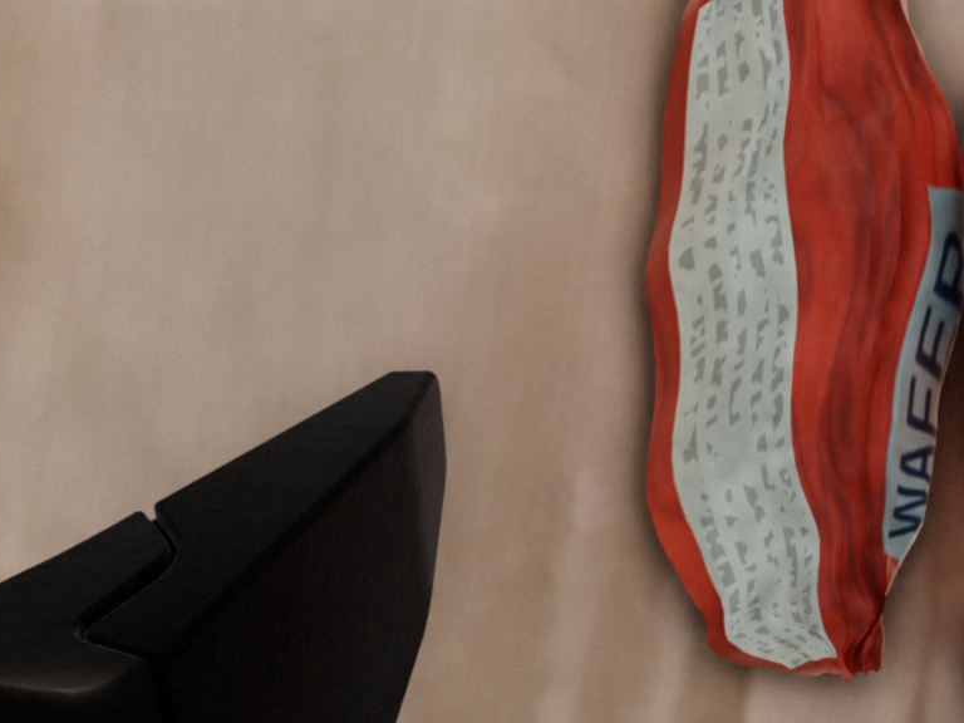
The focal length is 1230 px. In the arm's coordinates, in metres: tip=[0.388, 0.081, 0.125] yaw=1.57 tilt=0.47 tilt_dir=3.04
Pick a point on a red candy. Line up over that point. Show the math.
Red candy: pixel (781, 569)
Going straight down, the gripper lands at: (726, 412)
Offset right in the picture: about 0.006 m
Offset up in the picture: about -0.018 m
Picture right, in the arm's axes = (cos(yaw), sin(yaw)) = (cos(1.57), sin(1.57)) = (0.001, 1.000)
Picture up, in the arm's axes = (-sin(yaw), cos(yaw)) = (-1.000, 0.001)
Move = offset right * picture right + offset up * picture up = 0.006 * (0.001, 1.000) + (-0.018) * (-1.000, 0.001) = (0.018, 0.006) m
Goal = tip + move = (0.388, 0.081) + (0.018, 0.006) = (0.406, 0.087) m
Length of the move = sqrt(0.018^2 + 0.006^2) = 0.019 m
Lined up before moving (within 0.02 m)? 0.019 < 0.02, so yes
